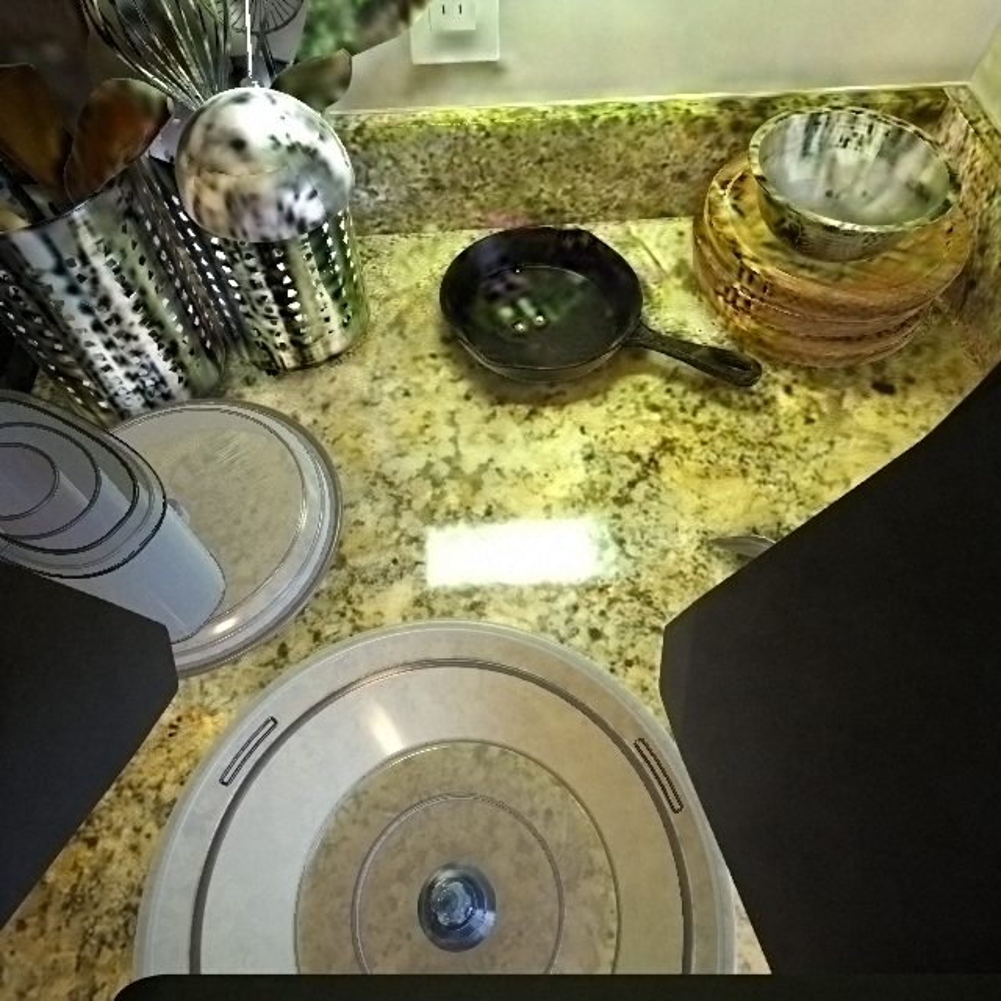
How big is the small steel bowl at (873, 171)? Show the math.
Real size ≈ 13.2 cm
Edges: (758, 200), (952, 156)
Apparent size = sqrt((952 - 758)^2 + (200 - 156)^2) = 199 px
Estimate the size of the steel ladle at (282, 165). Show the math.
Real size ≈ 8.3 cm
Edges: (175, 165), (351, 165)
Apparent size = 351 - 175 = 176 px
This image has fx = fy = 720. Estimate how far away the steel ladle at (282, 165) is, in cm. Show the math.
Depth = focal length * real size / apparent size = 720 * 8.3 / 176 = 34.0 cm
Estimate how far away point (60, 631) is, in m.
0.082
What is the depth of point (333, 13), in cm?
38.6
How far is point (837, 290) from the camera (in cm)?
49.5
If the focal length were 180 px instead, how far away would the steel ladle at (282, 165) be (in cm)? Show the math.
Depth = focal length * real size / apparent size = 180 * 8.3 / 176 = 8.5 cm
